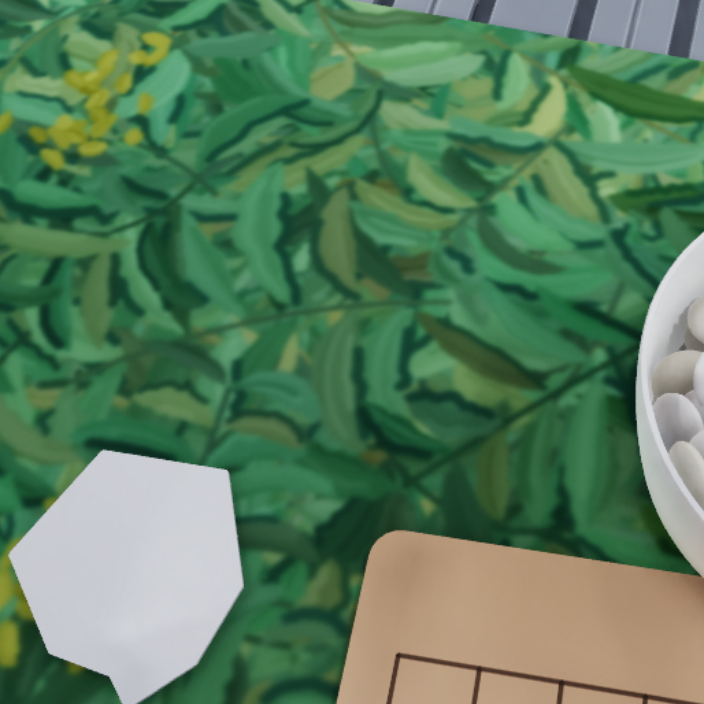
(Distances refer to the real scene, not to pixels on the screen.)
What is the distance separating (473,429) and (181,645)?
105mm

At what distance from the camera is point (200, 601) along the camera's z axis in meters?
0.27

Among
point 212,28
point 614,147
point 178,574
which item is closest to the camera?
point 178,574

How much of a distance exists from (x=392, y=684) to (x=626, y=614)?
0.07m

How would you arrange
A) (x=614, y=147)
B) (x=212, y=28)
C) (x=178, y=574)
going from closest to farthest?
(x=178, y=574) → (x=614, y=147) → (x=212, y=28)

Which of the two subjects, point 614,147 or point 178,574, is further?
point 614,147

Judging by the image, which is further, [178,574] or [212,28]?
[212,28]

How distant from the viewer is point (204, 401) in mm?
304

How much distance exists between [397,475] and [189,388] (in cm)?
7.4

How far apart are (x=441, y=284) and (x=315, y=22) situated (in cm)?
13.4

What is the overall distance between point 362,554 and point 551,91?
189mm

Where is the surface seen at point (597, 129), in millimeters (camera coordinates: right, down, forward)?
(91, -82, 337)

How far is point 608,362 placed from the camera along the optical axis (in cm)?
29.2

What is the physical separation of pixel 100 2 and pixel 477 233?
19.1 cm

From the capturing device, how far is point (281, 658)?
263mm

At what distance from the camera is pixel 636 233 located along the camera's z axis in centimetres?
31.3

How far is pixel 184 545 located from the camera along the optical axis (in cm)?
28.0

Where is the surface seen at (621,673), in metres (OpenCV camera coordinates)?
(0.073, 0.087, 0.245)

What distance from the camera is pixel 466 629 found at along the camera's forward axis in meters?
0.26

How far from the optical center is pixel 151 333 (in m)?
0.32

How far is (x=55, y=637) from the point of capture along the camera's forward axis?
0.893ft

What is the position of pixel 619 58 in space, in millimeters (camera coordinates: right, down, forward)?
(103, -113, 352)
